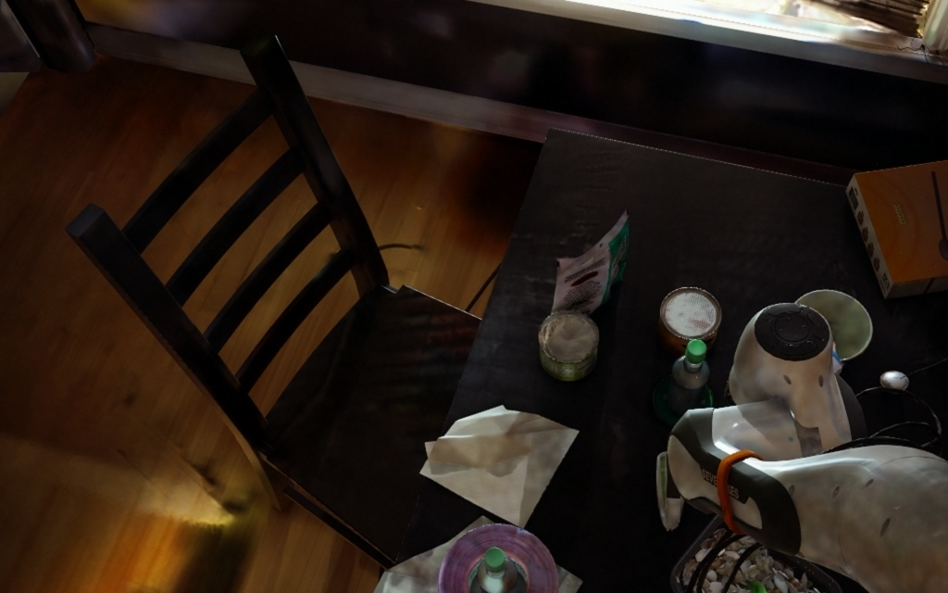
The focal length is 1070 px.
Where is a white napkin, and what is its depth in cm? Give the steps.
Pixel: (506, 467)
Edge pixels: (451, 425), (550, 480)
Size in the image = sqrt((550 - 451)^2 + (480 - 425)^2) = 113 px
Real size: about 15.8 cm
Depth = focal length * real size / size in the image = 1070 * 15.8 / 113 = 149.6 cm
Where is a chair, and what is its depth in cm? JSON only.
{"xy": [324, 437], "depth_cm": 184.6}
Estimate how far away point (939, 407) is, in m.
1.49
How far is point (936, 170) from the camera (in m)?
1.63
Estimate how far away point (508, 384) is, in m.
1.55
